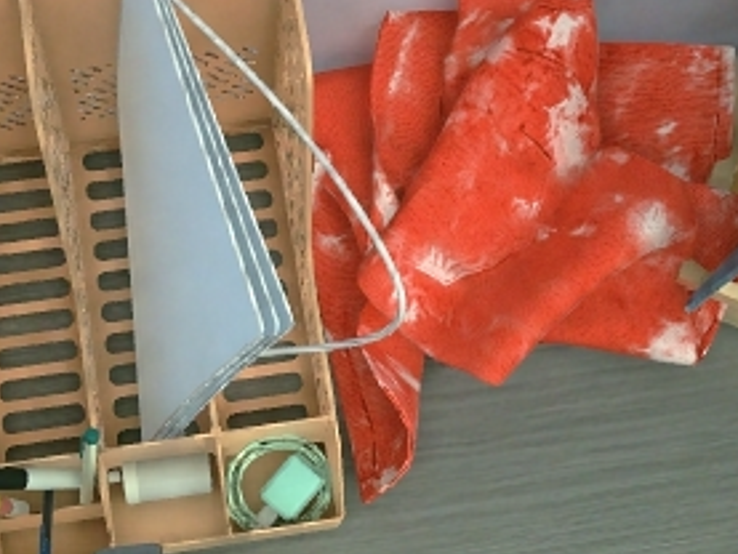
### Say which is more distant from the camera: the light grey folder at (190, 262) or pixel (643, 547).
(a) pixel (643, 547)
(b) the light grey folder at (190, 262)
(a) pixel (643, 547)

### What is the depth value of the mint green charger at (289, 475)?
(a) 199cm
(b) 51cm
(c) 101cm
(c) 101cm

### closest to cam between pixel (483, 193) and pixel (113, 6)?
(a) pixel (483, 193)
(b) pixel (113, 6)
(b) pixel (113, 6)

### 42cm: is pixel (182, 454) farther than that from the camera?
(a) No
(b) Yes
(b) Yes

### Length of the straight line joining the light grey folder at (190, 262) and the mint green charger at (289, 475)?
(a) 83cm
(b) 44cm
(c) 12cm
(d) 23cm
(d) 23cm

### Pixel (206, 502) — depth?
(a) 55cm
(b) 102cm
(b) 102cm

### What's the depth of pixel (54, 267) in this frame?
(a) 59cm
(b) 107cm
(b) 107cm

